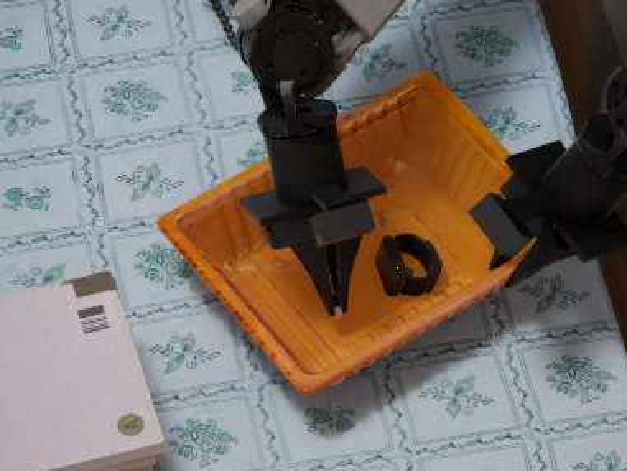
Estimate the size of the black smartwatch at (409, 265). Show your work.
Actual span ≈ 5.5 cm
Edge pixels: (375, 265), (442, 265)
Apparent span = 442 - 375 = 67 px
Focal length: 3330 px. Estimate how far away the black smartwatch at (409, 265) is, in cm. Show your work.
Depth = focal length * actual span / apparent span = 3330 * 5.5 / 67 = 273.4 cm
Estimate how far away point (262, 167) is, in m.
2.657
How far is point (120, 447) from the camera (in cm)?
245.3
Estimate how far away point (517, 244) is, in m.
2.478
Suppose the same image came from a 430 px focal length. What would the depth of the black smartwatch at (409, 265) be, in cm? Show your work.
Depth = focal length * actual span / apparent span = 430 * 5.5 / 67 = 35.3 cm
